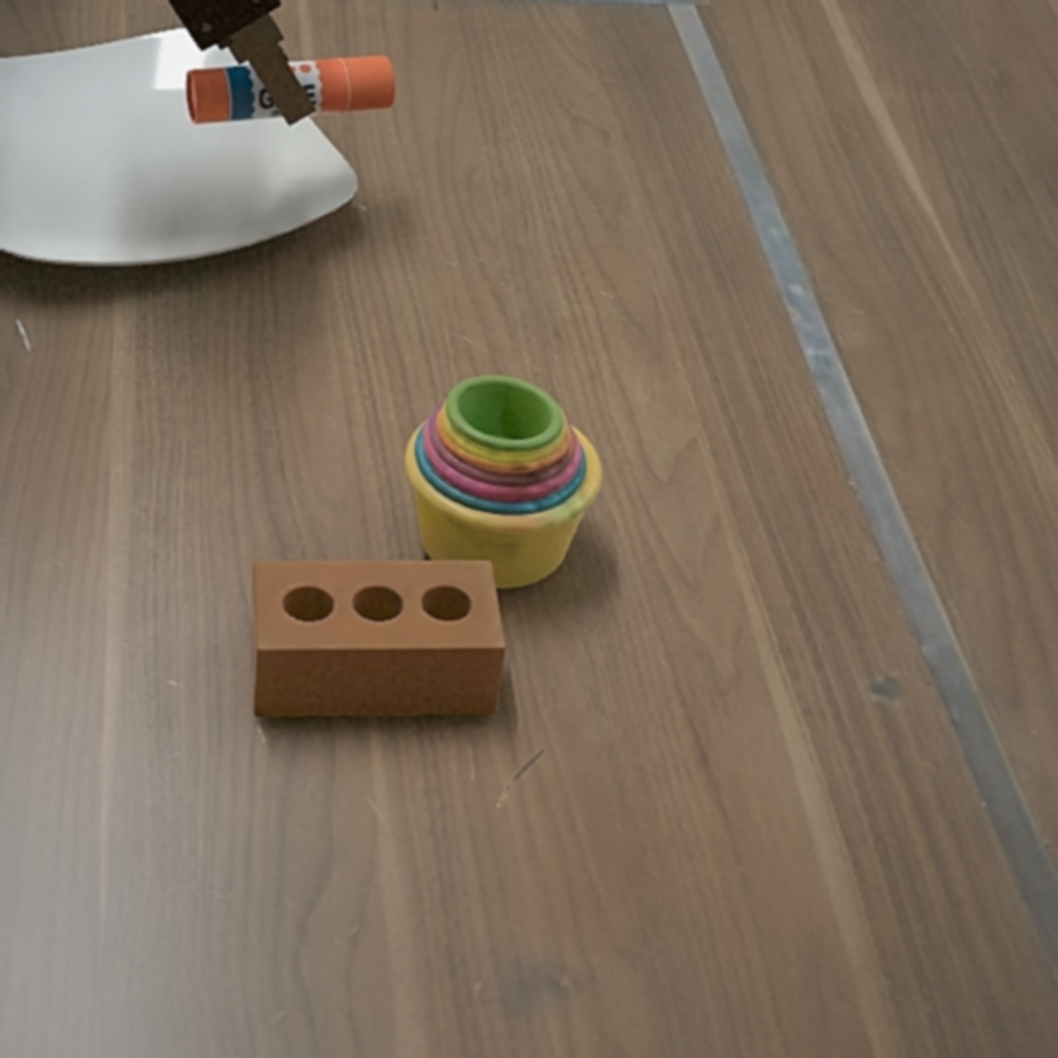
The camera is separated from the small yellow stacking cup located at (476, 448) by 37.2 in.
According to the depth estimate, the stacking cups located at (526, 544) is 37.9 in from the camera.
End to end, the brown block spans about 4.0 in.
